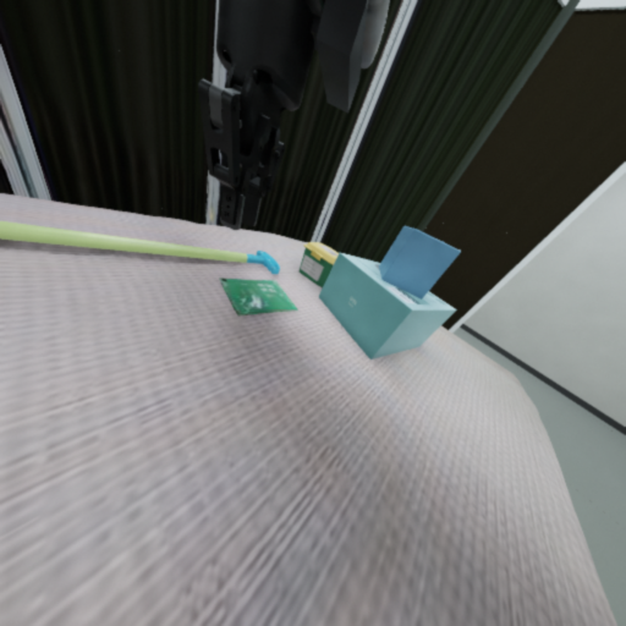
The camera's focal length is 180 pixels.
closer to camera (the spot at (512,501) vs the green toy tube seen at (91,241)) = the spot at (512,501)
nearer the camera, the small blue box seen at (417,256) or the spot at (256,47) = the spot at (256,47)
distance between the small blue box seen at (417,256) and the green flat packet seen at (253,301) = 24 cm
